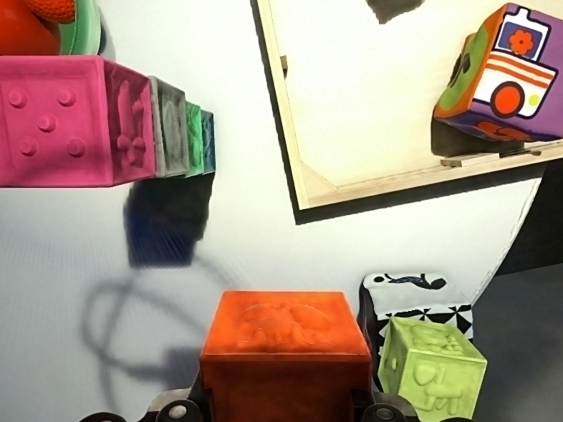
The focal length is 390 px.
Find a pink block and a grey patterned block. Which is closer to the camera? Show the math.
Pink block: at (84, 111), depth ≈ 16.6 cm
Grey patterned block: at (176, 156), depth ≈ 24.7 cm
Compare the depths: 16.6 < 24.7
Answer: pink block
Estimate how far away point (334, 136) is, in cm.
36.9
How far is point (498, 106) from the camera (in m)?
0.28
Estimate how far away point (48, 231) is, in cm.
39.9
